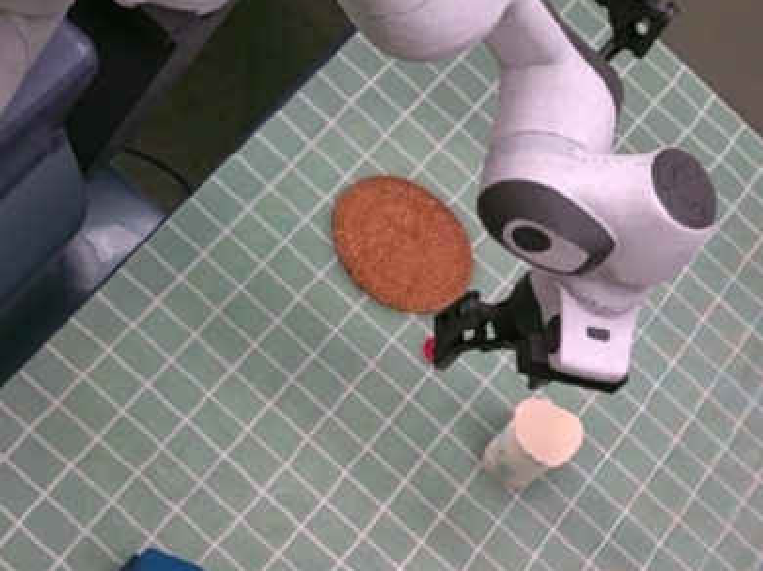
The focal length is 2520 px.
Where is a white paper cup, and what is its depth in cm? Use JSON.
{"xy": [544, 431], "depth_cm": 245.2}
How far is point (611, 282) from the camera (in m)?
1.996
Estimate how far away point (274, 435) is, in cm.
234.1
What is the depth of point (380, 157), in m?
2.551
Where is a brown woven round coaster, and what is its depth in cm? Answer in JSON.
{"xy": [402, 221], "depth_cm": 251.9}
